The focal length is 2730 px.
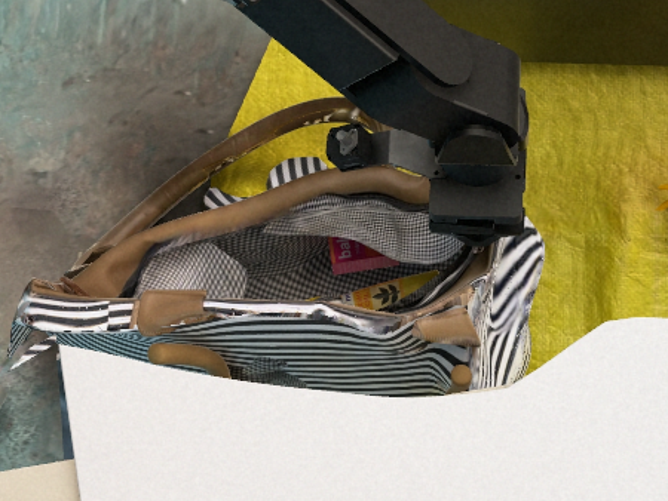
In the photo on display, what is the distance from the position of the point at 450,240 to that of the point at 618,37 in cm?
25.2

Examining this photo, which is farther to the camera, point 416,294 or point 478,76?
point 416,294

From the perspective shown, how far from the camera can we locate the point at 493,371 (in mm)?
2091

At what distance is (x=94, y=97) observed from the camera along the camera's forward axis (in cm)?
231.9

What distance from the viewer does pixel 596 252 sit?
2245 mm

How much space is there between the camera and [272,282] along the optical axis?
7.288 feet

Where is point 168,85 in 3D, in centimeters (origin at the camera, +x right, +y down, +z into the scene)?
(-14.0, -14.0, 231.8)

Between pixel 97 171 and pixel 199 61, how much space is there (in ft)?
0.427

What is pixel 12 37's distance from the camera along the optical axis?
7.678ft

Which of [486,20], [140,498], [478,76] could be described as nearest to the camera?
[140,498]

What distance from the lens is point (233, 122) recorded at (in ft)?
7.578

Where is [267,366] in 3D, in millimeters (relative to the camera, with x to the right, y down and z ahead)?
(-50, 88, 2070)

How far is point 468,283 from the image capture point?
201.6 centimetres

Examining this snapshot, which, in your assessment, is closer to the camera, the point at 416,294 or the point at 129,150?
the point at 416,294

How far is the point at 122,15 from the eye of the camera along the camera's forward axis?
2344 mm

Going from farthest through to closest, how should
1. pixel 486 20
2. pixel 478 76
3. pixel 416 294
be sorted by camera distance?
pixel 486 20, pixel 416 294, pixel 478 76

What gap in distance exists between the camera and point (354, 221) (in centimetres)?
210.5

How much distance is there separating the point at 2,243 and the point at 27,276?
0.036 metres

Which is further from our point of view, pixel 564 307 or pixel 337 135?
pixel 564 307

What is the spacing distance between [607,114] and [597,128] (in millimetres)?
15

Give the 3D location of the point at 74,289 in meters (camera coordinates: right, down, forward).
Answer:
(-0.194, 0.029, 2.051)

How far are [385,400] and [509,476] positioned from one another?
0.245 ft
